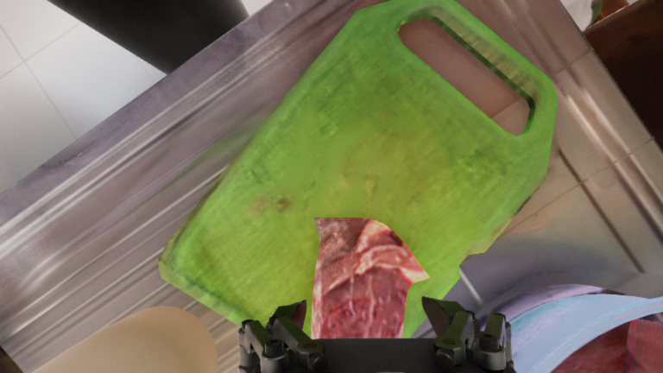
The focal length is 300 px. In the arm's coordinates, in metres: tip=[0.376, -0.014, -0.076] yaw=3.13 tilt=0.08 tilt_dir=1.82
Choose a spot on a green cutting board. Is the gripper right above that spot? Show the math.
Green cutting board: at (452, 179)
Going straight down, the gripper lands at: (362, 298)
Error right in the picture ≈ 0.074 m
Error up in the picture ≈ 0.087 m
Picture right, in the arm's axes = (cos(yaw), sin(yaw)) = (cos(3.13), sin(3.13)) = (-1.000, 0.012)
Picture up, in the arm's axes = (-sin(yaw), cos(yaw)) = (-0.012, -1.000)
Move = error right × picture right + error up × picture up = 0.074 × (-1.000, 0.012) + 0.087 × (-0.012, -1.000) = (-0.075, -0.086) m
Goal = tip + move = (0.376, -0.014) + (-0.075, -0.086) = (0.301, -0.100) m
Length of the move = √((-0.075)² + (-0.086)²) = 0.114 m
Lined up (within 0.02 m)? 0.114 ≥ 0.02, so no
